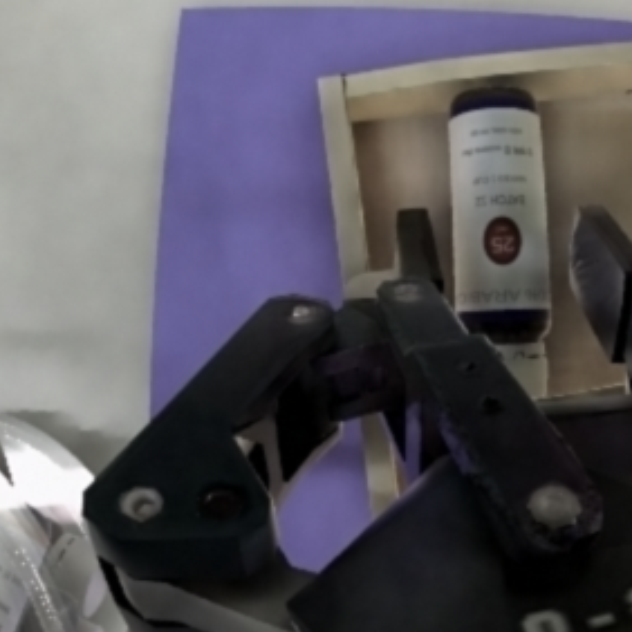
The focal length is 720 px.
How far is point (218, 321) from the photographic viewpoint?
0.20 meters

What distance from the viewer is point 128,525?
0.08 meters

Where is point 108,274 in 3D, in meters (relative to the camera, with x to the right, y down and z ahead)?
(-0.060, -0.011, 0.201)

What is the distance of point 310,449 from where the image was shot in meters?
0.12

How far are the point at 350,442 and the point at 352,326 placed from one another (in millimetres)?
75

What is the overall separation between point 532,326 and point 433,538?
0.317 feet

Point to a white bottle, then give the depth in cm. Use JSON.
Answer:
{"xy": [482, 149], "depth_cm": 16.8}

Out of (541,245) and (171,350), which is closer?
(541,245)

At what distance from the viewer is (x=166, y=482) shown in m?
0.09

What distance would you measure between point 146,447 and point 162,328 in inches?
4.23

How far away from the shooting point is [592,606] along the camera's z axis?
0.07 meters

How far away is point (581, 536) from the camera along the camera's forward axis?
70mm

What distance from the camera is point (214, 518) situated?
0.08 metres

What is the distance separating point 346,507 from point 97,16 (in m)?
0.17

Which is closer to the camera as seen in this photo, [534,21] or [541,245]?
[541,245]

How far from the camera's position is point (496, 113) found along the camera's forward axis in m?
0.17

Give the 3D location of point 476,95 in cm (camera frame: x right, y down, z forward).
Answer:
(4.0, -5.5, 16.9)
